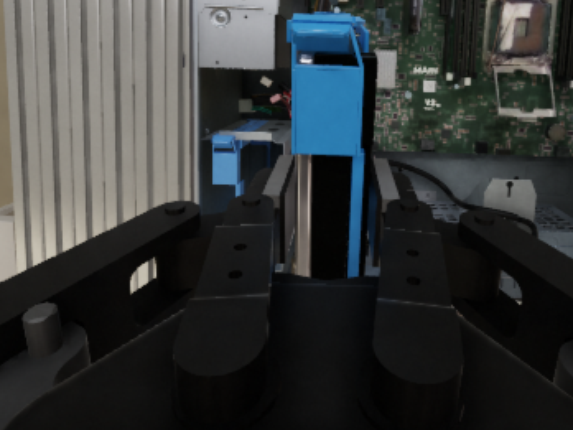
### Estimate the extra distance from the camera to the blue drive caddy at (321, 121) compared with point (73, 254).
2.5 centimetres

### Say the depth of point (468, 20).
41.3 centimetres

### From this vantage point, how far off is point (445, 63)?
43.2 centimetres

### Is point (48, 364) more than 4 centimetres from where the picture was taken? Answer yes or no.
Yes

